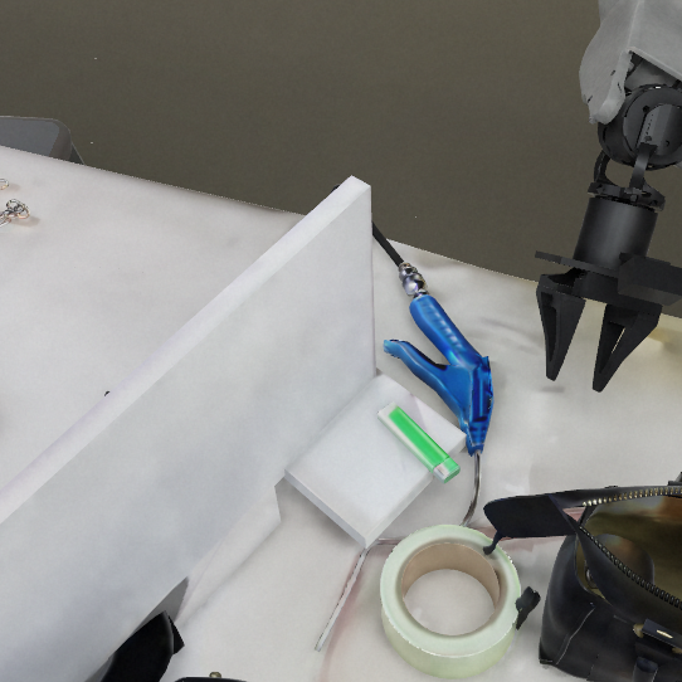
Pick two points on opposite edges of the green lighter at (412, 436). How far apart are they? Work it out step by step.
Actual size ≈ 8.7 cm
Edge pixels: (383, 407), (452, 476)
Apparent size = √((452 - 383)² + (476 - 407)²) = 98 px
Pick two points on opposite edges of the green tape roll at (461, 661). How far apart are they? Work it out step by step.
Actual size ≈ 12.3 cm
Edge pixels: (450, 524), (450, 679)
Apparent size = 679 - 524 = 155 px
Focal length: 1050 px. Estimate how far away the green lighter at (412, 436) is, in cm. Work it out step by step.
Distance = focal length · actual size / apparent size = 1050 · 8.7 / 98 = 93.2 cm
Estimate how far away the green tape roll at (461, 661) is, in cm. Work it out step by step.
Distance = focal length · actual size / apparent size = 1050 · 12.3 / 155 = 83.3 cm
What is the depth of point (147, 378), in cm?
68.5
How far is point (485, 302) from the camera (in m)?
1.09
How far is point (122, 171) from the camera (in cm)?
234.0
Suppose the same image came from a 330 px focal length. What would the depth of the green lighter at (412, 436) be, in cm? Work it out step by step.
Distance = focal length · actual size / apparent size = 330 · 8.7 / 98 = 29.3 cm
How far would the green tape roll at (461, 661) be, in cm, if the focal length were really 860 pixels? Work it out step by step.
Distance = focal length · actual size / apparent size = 860 · 12.3 / 155 = 68.2 cm
